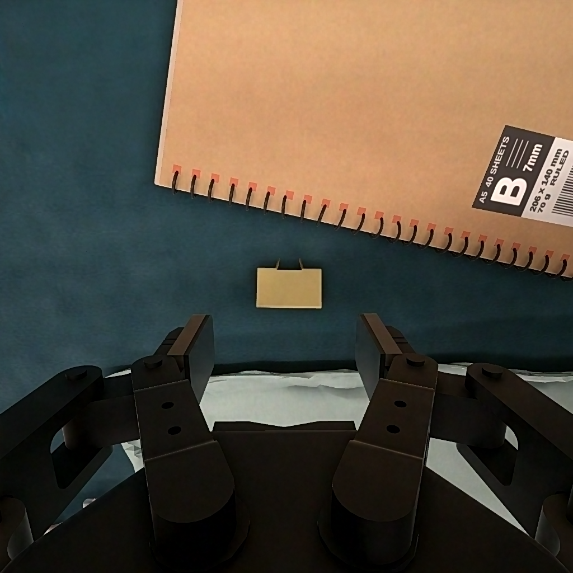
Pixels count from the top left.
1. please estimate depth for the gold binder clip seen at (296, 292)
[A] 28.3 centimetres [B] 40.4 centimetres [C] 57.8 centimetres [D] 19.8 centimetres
[D]
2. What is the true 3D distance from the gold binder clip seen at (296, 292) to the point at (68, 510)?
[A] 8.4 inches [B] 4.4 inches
[A]
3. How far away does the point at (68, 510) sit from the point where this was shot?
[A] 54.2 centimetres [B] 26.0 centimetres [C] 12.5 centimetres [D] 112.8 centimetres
[B]
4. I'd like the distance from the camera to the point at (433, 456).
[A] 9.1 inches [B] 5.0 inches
[A]
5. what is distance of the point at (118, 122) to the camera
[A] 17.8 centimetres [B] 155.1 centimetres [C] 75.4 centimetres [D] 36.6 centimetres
[A]
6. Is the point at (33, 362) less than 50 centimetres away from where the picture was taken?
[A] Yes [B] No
[A]
